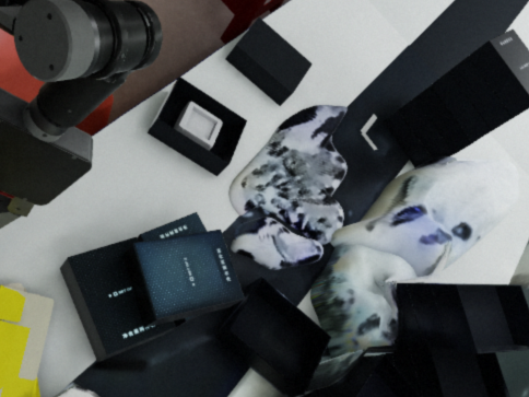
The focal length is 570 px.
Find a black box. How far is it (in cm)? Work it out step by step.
Pixel: (171, 275)
Edge pixels: (132, 287), (232, 262)
Size in the image = √((232 − 132)² + (287 − 262)²) = 103 px
True size ≈ 17.6 cm
Distance = focal length × true size ÷ size in the image = 570 × 17.6 ÷ 103 = 97.4 cm
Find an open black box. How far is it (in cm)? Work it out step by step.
Pixel: (269, 336)
Edge pixels: (251, 368), (300, 310)
Size in the image = √((300 − 251)² + (368 − 310)²) = 76 px
True size ≈ 14.4 cm
Distance = focal length × true size ÷ size in the image = 570 × 14.4 ÷ 76 = 108.0 cm
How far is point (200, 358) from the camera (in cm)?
99.5
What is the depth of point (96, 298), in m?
0.90
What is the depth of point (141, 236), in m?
0.97
